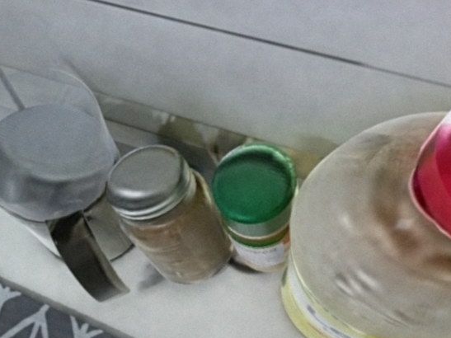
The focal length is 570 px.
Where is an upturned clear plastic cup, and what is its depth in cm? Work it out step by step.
Pixel: (38, 167)
Edges: (9, 74), (57, 218)
Apparent size = √((57 − 9)² + (218 − 74)²) = 152 px
True size ≈ 7.6 cm
Depth = focal length × true size / apparent size = 570 × 7.6 / 152 = 28.5 cm
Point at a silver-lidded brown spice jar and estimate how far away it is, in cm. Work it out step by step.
Pixel: (197, 250)
Edges: (135, 244), (206, 184)
Apparent size = √((206 − 135)² + (244 − 184)²) = 93 px
True size ≈ 5.0 cm
Depth = focal length × true size / apparent size = 570 × 5.0 / 93 = 30.6 cm
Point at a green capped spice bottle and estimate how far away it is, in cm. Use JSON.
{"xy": [280, 246], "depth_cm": 30.5}
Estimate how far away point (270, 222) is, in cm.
26.7
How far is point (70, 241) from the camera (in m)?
0.284
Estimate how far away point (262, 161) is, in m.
0.272
